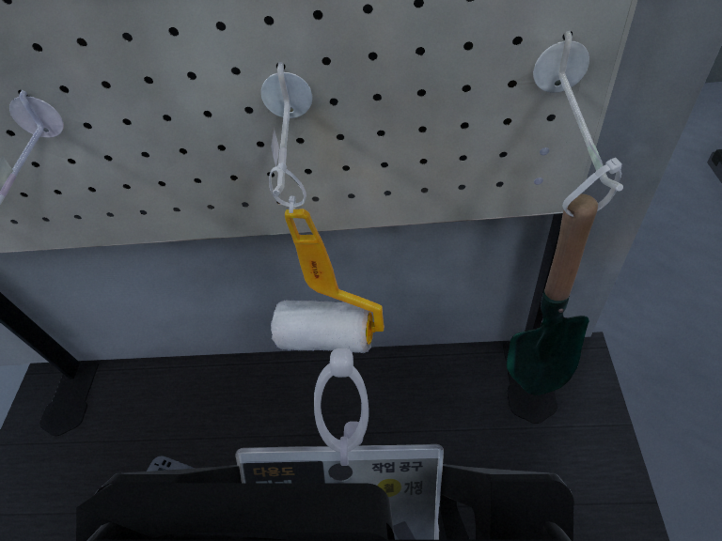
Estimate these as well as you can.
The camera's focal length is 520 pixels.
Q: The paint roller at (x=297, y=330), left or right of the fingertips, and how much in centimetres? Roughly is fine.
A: Probably 4 cm left.
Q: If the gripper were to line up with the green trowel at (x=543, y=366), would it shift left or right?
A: Right, that's it.
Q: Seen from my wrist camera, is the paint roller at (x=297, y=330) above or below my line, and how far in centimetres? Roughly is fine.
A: Roughly 2 cm up.
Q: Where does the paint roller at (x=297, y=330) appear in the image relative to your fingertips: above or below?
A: The paint roller at (x=297, y=330) appears above the fingertips in the image.
